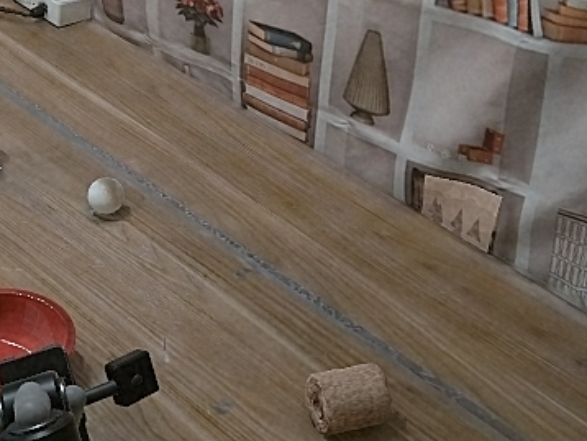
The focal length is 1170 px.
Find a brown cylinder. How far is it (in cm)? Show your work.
Position in the image: (328, 397)
Edge pixels: (306, 407), (388, 390)
Size in the image = √((388 - 306)² + (407 - 390)²) = 84 px
Real size ≈ 9.1 cm
Distance = focal length · real size / size in the image = 1170 · 9.1 / 84 = 126.8 cm
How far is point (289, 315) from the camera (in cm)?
140.7
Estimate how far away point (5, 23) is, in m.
2.016
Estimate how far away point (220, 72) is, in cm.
184.9
